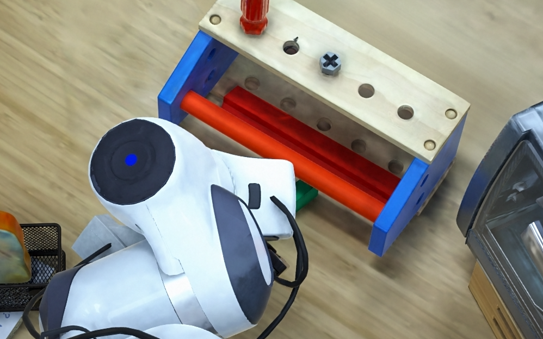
Quick one: depth of the wooden crate stand seen at (x=479, y=281)? approx. 1.74 metres
From where this photo was taken, how far away is the black mesh organizer seen at (x=34, y=288)? approx. 1.69 metres
Estimate the distance from the camera to the red toy screwdriver seen at (x=257, y=19). approx. 1.72 metres
